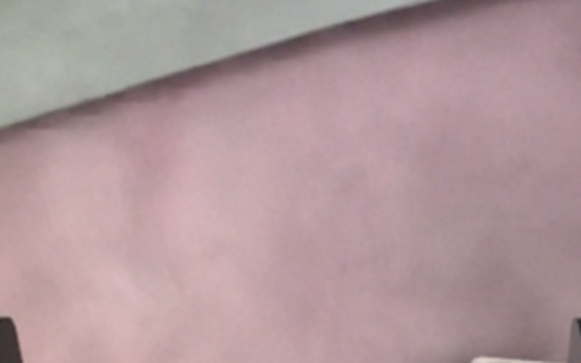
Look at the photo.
depth to the spot at <18, 102> (centimeters) = 28.0
the spot at <76, 34> depth from viewpoint (centimeters) = 27.9
range to the spot at <102, 83> (centimeters) = 28.0
3D dist the spot at <85, 16> to the spot at <76, 34> (centimeters) = 0.5
the spot at <85, 16> observed depth (centimeters) = 28.0
